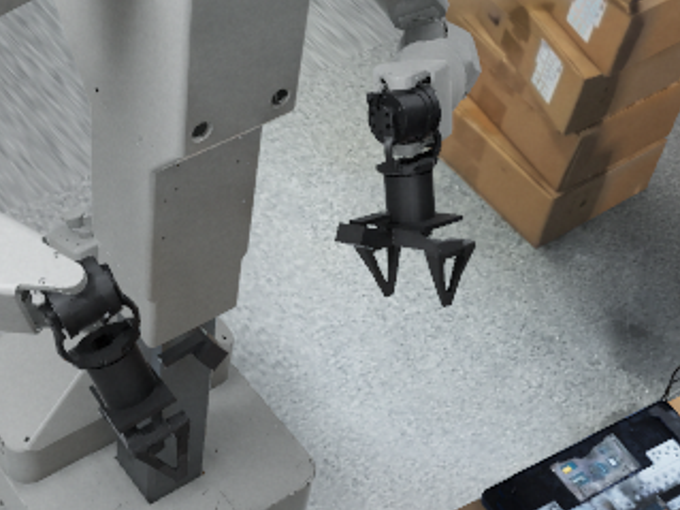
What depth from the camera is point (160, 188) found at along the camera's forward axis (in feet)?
5.838

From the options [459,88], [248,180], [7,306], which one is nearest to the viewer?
[7,306]

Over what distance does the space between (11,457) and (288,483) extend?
50.8cm

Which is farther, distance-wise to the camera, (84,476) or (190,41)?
(84,476)

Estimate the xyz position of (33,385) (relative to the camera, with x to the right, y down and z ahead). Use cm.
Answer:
(-54.5, 23.1, 237.4)

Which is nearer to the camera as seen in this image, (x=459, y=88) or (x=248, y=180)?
(x=459, y=88)

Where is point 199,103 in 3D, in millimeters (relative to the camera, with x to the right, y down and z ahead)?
(-168, -180, 1610)

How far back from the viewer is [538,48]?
3.007 m

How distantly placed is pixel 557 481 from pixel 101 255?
806mm

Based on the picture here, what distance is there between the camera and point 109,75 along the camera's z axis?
172.2 cm

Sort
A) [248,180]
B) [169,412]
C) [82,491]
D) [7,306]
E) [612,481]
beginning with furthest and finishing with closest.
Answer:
[82,491] → [169,412] → [248,180] → [612,481] → [7,306]

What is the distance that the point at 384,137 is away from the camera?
5.013ft

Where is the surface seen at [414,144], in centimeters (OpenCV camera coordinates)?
(8.5, -12.6, 155.3)

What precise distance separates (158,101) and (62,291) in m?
0.441

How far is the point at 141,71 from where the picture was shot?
1641mm

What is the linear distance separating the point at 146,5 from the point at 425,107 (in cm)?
34.3

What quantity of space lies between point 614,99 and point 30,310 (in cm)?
202.0

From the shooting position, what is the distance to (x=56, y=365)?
93.38 inches

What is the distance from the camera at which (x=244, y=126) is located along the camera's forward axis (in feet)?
5.578

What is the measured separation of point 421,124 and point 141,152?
15.81 inches

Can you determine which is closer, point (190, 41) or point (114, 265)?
point (190, 41)

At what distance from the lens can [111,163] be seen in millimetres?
1834

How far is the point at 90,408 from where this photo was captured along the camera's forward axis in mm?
2393
